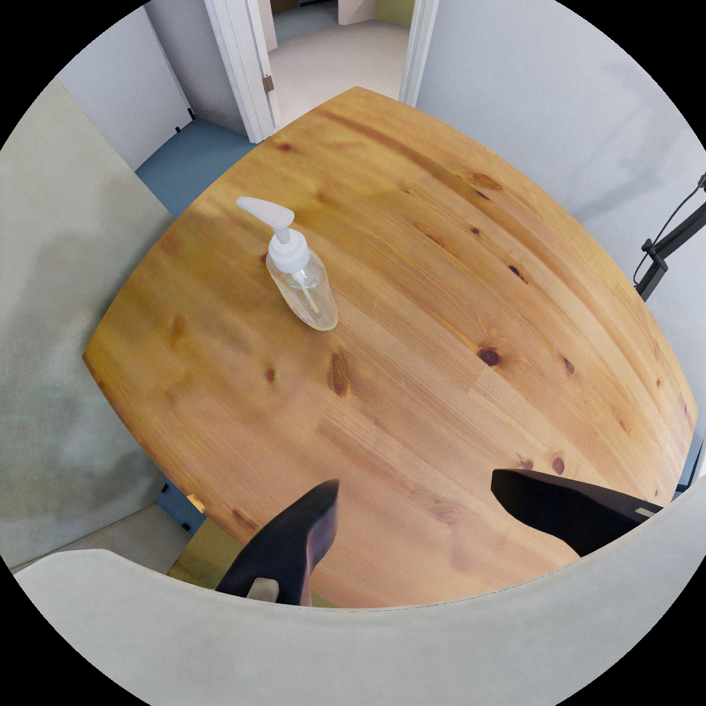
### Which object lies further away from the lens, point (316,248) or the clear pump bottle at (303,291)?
I'd go with point (316,248).

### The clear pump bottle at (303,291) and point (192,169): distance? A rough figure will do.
Roughly 1.69 m.

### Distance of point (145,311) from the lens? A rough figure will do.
Looks like 0.32 m.

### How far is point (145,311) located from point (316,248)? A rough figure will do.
Around 0.26 m.

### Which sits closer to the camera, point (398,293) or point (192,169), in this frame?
The closer one is point (398,293).

